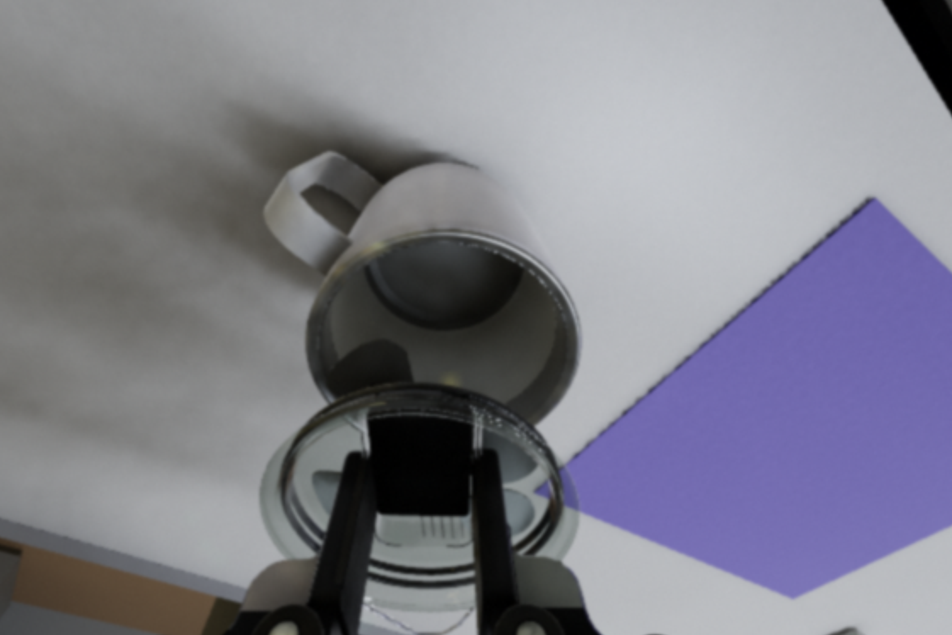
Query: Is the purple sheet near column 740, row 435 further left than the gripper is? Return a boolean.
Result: false
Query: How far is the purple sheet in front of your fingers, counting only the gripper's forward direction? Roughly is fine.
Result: 5 inches
